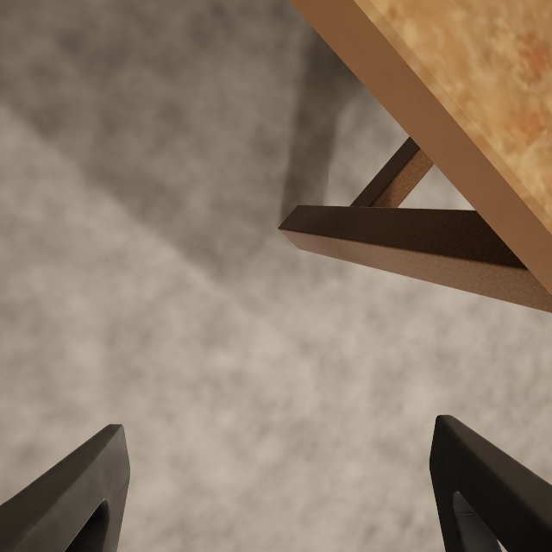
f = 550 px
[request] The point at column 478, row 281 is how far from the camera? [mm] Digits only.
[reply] 510
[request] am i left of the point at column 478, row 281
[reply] yes
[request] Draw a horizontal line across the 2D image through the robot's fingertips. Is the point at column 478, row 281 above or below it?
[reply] above
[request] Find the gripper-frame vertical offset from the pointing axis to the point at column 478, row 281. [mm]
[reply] down 148
